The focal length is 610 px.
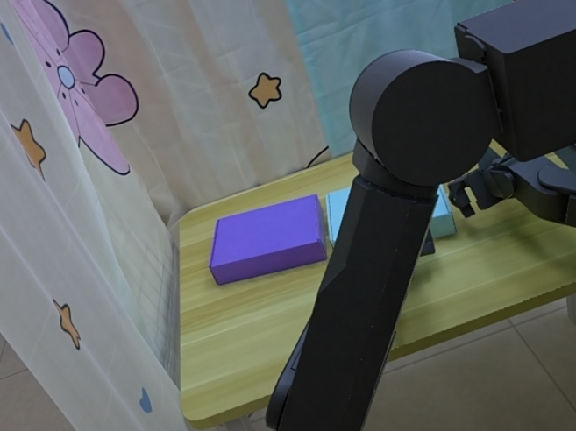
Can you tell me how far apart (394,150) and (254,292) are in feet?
2.119

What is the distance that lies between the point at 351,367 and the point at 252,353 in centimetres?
41.5

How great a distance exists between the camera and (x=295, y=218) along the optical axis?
1229mm

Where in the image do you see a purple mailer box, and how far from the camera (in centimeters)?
(279, 235), 120.1 centimeters

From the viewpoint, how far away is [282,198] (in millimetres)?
1397

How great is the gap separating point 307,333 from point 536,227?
589 millimetres

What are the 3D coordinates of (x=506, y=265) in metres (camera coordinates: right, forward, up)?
(0.358, 1.027, -0.082)

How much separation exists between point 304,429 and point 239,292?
50.8 centimetres

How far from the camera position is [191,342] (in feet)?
3.648

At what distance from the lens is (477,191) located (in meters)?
1.050

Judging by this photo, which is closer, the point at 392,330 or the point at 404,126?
the point at 404,126

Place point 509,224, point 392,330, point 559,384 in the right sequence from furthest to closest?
1. point 559,384
2. point 509,224
3. point 392,330

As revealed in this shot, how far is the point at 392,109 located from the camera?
56.2 centimetres

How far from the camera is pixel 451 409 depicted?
1.706m

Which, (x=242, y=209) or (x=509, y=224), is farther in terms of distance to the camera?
(x=242, y=209)

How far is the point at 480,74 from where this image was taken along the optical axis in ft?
1.839

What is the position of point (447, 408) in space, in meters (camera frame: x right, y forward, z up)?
(0.429, 1.712, -0.518)

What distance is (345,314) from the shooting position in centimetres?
64.3
